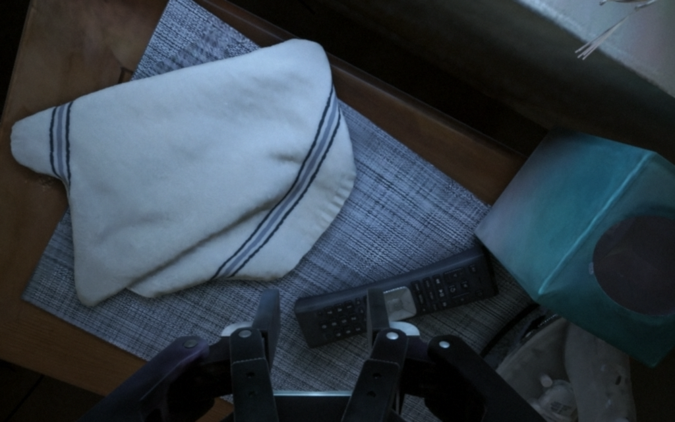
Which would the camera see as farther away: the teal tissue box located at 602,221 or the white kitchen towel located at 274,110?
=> the white kitchen towel
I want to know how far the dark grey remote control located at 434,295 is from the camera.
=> 420 mm
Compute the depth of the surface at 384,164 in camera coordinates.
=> 402 mm
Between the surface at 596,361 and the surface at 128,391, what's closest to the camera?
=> the surface at 128,391
